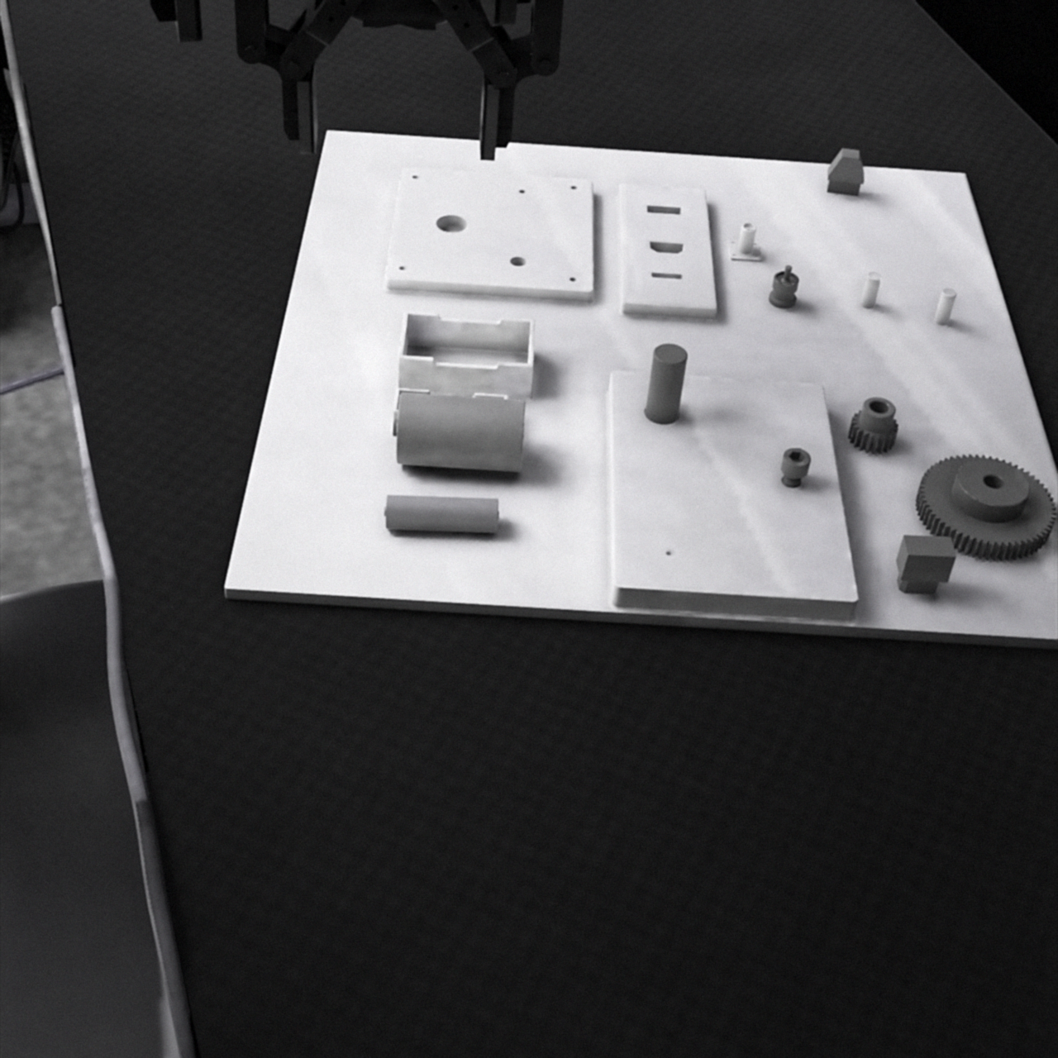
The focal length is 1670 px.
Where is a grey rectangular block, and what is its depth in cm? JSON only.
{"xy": [919, 556], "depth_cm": 71.8}
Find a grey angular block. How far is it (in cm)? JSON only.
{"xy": [841, 173], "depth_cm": 96.5}
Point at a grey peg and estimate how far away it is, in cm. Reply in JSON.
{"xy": [672, 377], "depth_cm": 77.2}
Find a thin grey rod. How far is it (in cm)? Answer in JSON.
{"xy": [394, 512], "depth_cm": 73.7}
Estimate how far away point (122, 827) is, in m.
1.231
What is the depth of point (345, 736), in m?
0.668
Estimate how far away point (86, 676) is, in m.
1.331
